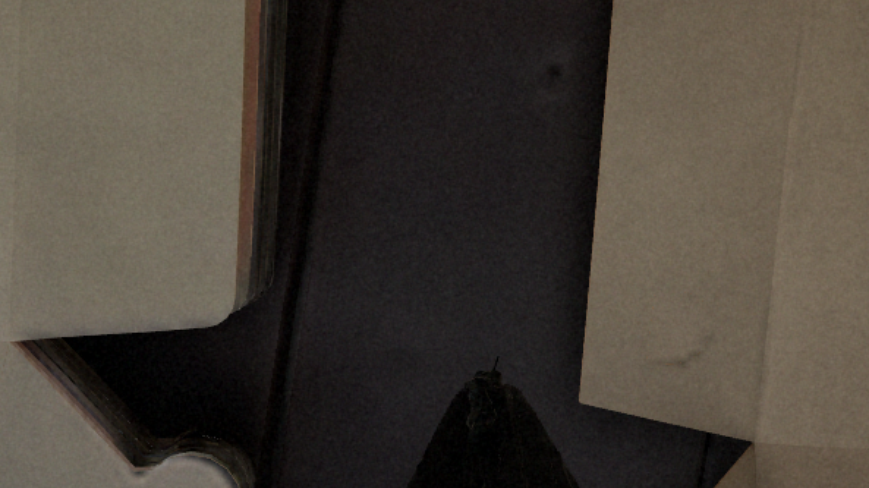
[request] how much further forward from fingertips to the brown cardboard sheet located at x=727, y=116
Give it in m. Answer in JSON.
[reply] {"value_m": 0.077}
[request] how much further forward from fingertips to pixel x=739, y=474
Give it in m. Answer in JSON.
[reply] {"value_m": 0.050}
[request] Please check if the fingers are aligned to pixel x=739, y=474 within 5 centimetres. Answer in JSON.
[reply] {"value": false}
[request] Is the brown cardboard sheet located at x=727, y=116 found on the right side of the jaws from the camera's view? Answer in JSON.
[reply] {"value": true}
